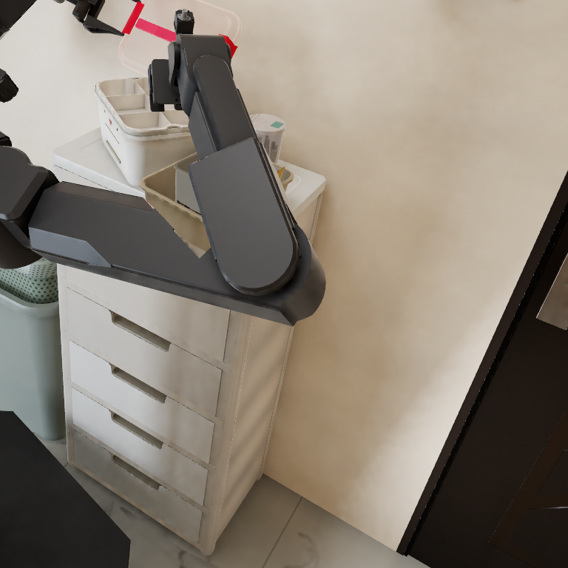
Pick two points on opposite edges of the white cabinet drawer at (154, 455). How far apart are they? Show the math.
Actual size ≈ 41.4 cm
Edges: (72, 403), (205, 488)
Size in pixels = √((205 − 72)² + (488 − 403)²) = 158 px
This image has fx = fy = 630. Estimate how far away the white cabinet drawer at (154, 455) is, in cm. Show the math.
Depth = focal length × actual size ÷ size in pixels = 630 × 41.4 ÷ 158 = 165.1 cm
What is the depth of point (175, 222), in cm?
106.1
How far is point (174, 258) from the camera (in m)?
0.660
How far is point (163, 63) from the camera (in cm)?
89.3
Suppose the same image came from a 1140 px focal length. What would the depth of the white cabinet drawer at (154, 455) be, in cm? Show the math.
Depth = focal length × actual size ÷ size in pixels = 1140 × 41.4 ÷ 158 = 298.7 cm
